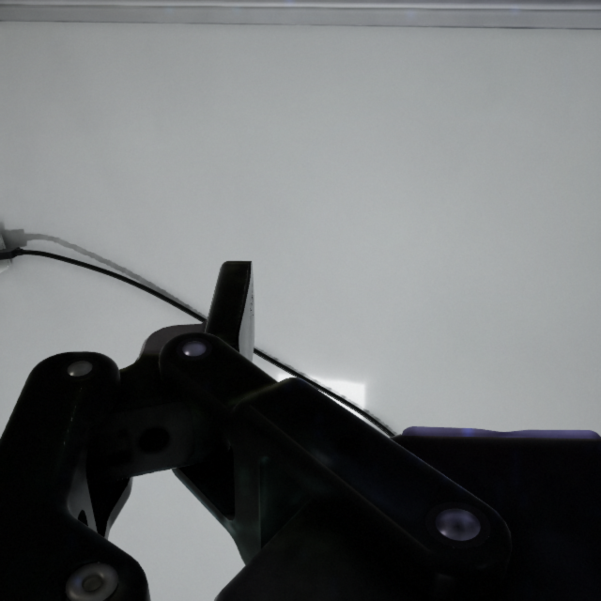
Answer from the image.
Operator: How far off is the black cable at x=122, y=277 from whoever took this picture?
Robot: Estimated at 51.7 cm.
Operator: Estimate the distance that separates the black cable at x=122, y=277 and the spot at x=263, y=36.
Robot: That's roughly 21.1 cm.
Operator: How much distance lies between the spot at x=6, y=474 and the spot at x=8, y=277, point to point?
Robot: Somewhere around 50.4 cm.
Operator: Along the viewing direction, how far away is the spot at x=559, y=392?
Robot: The depth is 48.8 cm.
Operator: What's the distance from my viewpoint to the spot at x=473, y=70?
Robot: It's about 41.7 cm away.
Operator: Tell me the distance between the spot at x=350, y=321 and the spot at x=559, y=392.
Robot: approx 16.2 cm
